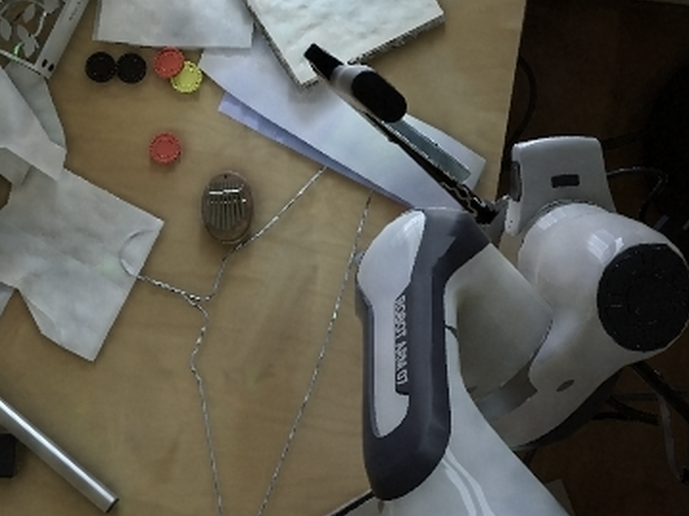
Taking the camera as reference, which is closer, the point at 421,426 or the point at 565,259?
the point at 421,426

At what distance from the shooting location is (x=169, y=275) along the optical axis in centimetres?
142.5

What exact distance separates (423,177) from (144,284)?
0.994 feet

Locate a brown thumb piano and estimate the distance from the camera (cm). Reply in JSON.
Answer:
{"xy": [231, 227], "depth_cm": 140.4}

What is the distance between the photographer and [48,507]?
4.662 ft

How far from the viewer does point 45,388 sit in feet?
4.69

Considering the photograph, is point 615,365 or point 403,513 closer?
point 403,513

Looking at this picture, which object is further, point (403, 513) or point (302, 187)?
point (302, 187)

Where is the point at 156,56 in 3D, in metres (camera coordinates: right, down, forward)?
(-0.193, -0.207, 1.437)

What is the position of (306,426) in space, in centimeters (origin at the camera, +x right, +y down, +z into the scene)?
(-3.8, 16.8, 139.9)

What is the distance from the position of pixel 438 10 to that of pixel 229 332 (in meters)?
0.38

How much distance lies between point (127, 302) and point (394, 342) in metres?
0.63

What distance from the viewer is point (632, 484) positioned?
82.41 inches

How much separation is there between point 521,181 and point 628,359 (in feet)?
0.58

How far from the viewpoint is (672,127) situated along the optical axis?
2.10 metres

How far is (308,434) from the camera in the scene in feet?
4.59

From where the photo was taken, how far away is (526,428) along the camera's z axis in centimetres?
93.7

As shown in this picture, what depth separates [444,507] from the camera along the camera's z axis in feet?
2.46
